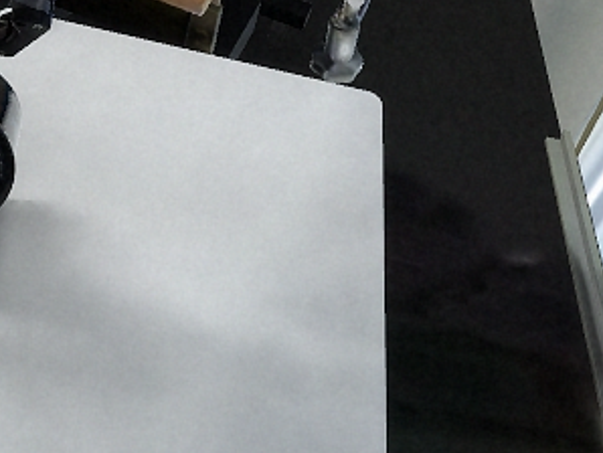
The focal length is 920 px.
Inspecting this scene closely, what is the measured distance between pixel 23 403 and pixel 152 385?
0.091m

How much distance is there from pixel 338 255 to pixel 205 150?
159 millimetres

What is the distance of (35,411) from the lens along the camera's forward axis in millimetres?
640

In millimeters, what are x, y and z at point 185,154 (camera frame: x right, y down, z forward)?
(-107, -66, 832)

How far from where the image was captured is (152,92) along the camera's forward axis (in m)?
0.876

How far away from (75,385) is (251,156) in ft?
0.935

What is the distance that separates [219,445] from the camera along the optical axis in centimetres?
65.9

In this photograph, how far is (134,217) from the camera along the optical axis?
770mm

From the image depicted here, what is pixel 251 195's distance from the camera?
0.821 meters

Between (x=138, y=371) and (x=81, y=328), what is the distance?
2.14 inches

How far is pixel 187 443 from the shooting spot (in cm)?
65.4

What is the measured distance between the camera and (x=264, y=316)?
73.9cm

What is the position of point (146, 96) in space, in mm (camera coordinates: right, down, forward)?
(-149, -125, 870)

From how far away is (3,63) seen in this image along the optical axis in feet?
2.788

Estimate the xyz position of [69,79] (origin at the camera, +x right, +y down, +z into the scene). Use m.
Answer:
(-0.221, -0.139, 0.858)

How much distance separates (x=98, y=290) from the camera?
28.16 inches
